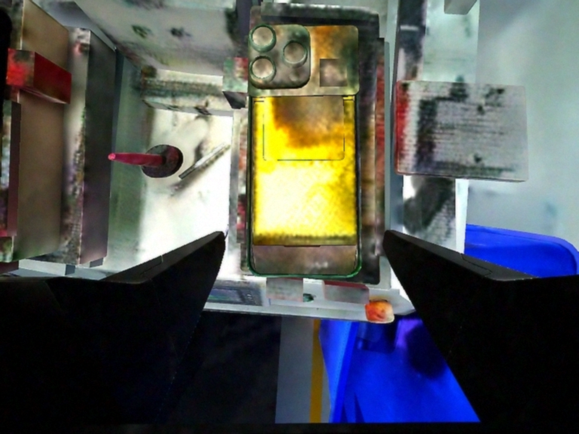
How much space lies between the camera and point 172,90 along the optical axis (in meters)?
0.20

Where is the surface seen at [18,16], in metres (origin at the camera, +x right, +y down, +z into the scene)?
(-0.176, -0.130, 0.133)

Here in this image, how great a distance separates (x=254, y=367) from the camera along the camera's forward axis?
399 millimetres

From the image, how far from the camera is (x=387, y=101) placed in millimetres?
163

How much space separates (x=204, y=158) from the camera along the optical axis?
0.678 feet

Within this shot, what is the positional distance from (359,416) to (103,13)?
845 millimetres

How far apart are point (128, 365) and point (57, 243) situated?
17.1 cm

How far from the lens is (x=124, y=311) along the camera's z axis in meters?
0.05

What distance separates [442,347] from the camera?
0.07 meters

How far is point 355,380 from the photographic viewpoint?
0.68 m

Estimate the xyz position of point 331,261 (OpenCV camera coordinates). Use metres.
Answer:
(0.025, 0.026, 0.122)

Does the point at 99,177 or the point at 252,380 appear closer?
the point at 99,177

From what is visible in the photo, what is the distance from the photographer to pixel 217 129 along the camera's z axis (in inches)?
8.34

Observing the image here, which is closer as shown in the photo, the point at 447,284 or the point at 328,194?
the point at 447,284

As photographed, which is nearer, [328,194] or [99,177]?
[328,194]

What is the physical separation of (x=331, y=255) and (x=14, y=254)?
0.20m

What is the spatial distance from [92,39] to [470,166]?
0.31 meters
